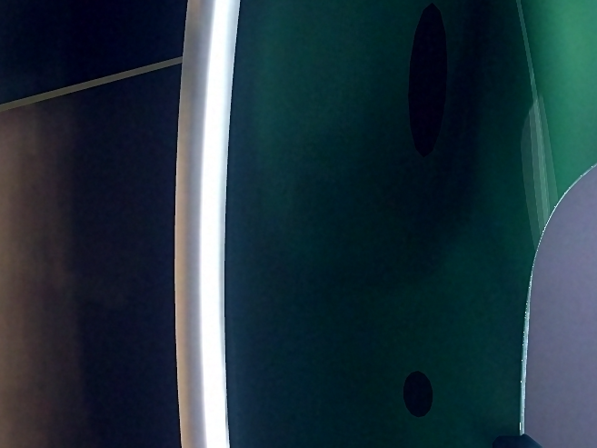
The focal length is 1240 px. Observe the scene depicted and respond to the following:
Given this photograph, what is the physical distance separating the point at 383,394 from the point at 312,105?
31 millimetres

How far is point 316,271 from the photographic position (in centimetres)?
12.8

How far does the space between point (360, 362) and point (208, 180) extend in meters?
0.025

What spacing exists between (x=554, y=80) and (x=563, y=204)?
0.073 metres

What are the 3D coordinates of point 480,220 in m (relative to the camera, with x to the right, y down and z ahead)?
(0.018, 0.000, 0.120)

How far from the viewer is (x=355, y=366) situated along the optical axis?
129mm

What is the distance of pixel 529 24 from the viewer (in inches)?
4.63

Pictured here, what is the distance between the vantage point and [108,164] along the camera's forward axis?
0.530 ft

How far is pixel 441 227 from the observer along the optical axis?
122 mm

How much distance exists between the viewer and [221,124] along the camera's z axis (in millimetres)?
130

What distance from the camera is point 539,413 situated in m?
0.195

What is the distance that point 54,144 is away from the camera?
0.155 metres

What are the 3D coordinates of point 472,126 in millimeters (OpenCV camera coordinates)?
(17, -9, 119)

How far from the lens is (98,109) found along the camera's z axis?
0.521ft

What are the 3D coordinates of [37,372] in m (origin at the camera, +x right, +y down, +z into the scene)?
(-0.033, 0.019, 0.159)
